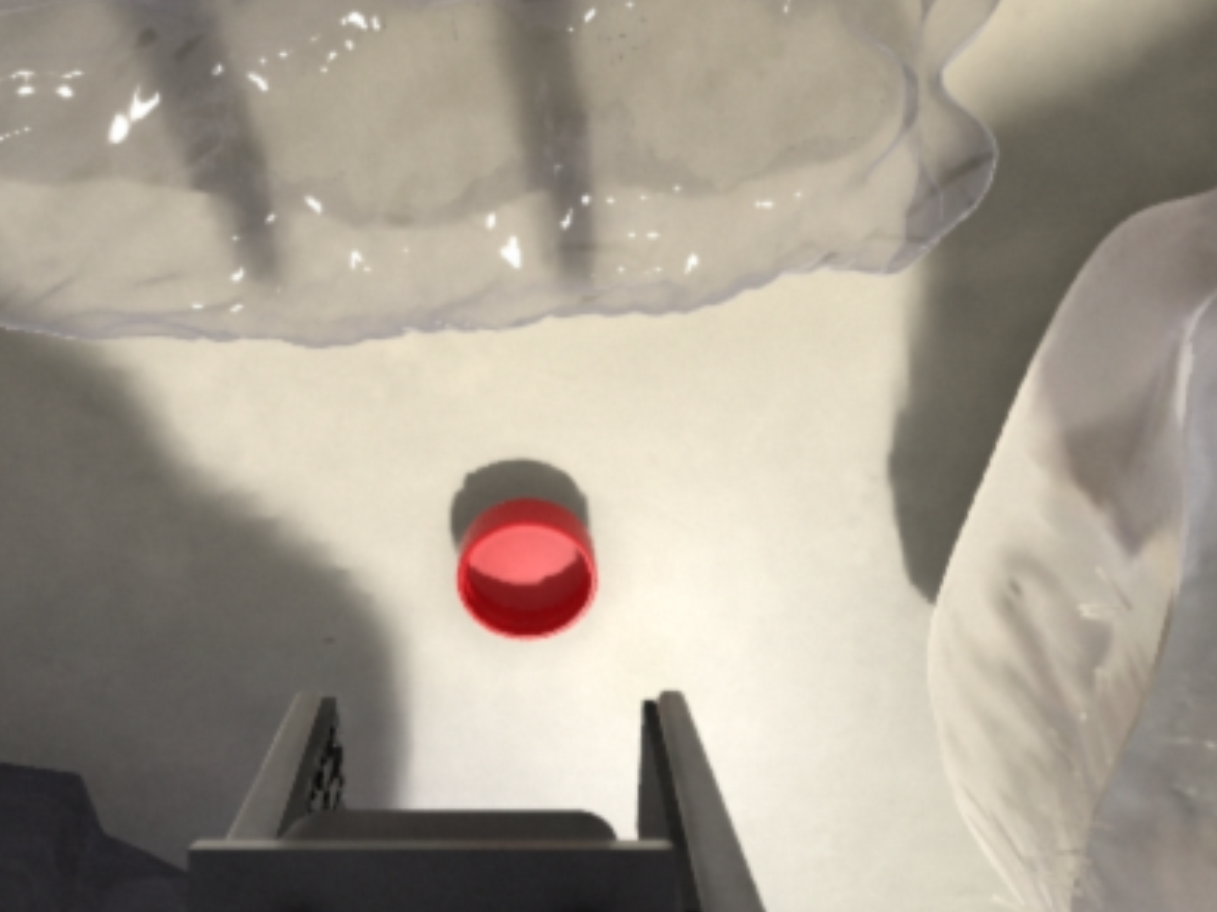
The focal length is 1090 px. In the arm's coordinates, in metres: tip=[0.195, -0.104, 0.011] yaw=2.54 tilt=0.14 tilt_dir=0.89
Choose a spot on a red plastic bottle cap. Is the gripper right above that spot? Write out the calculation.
Red plastic bottle cap: pixel (527, 561)
Going straight down, the gripper lands at: (503, 531)
Gap right in the image: about 0.006 m
Gap up in the image: about -0.008 m
Image right, in the arm's axes = (cos(yaw), sin(yaw)) = (cos(2.54), sin(2.54)) = (-0.824, 0.566)
Image up, in the arm's axes = (-sin(yaw), cos(yaw)) = (-0.566, -0.824)
Move = gap right * image right + gap up * image up = 0.006 * (-0.824, 0.566) + (-0.008) * (-0.566, -0.824) = (0.000, 0.010) m
Target = tip + move = (0.195, -0.104) + (0.000, 0.010) = (0.195, -0.094) m
Distance to move = sqrt(0.000^2 + 0.010^2) = 0.010 m
Lined up (within 0.02 m)? 0.010 < 0.02, so yes
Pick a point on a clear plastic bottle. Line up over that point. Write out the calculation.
Clear plastic bottle: pixel (129, 166)
Going straight down, the gripper lands at: (503, 531)
Gap right in the image: about -0.049 m
Gap up in the image: about 0.086 m
Image right, in the arm's axes = (cos(yaw), sin(yaw)) = (cos(2.54), sin(2.54)) = (-0.824, 0.566)
Image up, in the arm's axes = (-sin(yaw), cos(yaw)) = (-0.566, -0.824)
Move = gap right * image right + gap up * image up = -0.049 * (-0.824, 0.566) + 0.086 * (-0.566, -0.824) = (-0.008, -0.099) m
Target = tip + move = (0.195, -0.104) + (-0.008, -0.099) = (0.187, -0.203) m
Distance to move = sqrt((-0.008)^2 + (-0.099)^2) = 0.099 m
Lined up already (within 0.02 m)? 0.099 >= 0.02, so no
